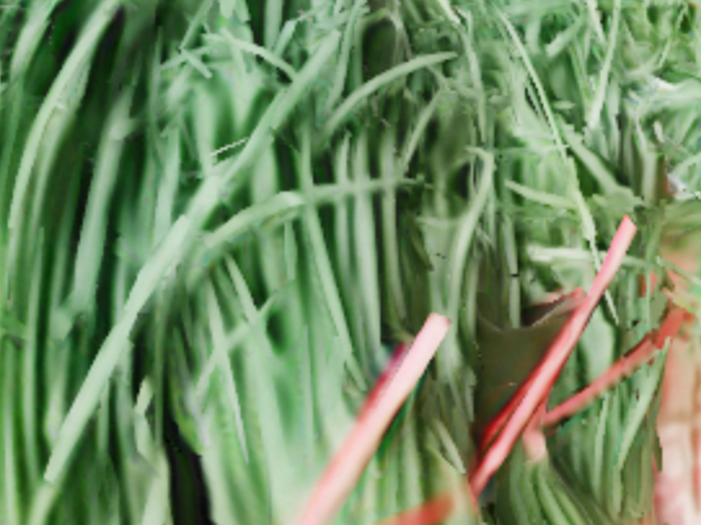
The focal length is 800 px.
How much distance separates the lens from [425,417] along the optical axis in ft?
0.884

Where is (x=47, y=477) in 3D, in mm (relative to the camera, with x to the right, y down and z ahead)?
(-89, 63, 219)

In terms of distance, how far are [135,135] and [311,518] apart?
143mm

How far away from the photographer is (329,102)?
295 millimetres

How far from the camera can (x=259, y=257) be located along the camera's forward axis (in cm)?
26.5

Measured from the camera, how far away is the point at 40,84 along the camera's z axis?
0.853 ft

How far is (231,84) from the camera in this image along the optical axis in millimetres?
281

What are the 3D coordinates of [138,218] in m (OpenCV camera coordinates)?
(-0.072, -0.013, 0.268)

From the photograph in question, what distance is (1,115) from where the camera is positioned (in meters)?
0.262

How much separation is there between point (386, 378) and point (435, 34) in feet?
0.604

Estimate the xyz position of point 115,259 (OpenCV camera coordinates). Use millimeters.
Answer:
(-79, 1, 264)

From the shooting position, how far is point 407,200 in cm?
30.6

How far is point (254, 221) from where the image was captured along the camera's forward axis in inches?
9.92

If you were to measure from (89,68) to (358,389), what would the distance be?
0.144 meters

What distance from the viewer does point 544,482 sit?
0.313 m

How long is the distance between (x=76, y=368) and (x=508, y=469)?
157 mm
